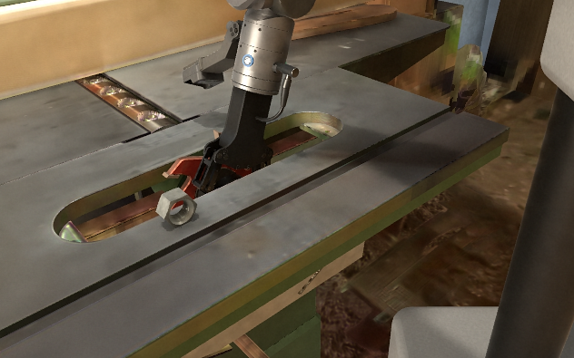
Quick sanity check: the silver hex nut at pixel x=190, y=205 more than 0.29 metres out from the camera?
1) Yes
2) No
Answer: 1)
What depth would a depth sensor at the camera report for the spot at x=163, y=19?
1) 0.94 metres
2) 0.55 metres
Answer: 1)
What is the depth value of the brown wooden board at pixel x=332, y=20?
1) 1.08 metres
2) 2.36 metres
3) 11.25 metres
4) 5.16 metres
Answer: 1)
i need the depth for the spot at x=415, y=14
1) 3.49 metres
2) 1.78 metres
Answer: 2)
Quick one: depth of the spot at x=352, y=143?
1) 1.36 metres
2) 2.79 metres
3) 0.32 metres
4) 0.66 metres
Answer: 4)
